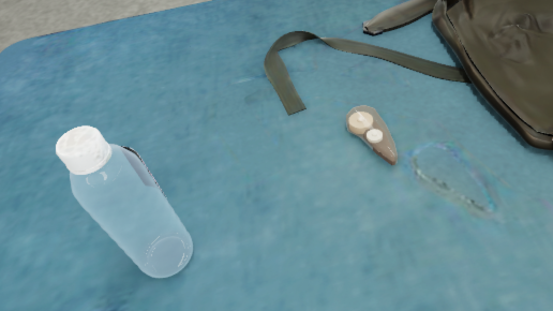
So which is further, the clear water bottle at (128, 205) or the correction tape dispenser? The correction tape dispenser is the more distant one.
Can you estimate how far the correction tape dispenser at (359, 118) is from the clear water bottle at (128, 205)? I get 27.2 cm.
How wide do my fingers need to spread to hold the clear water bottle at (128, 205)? roughly 5.2 cm
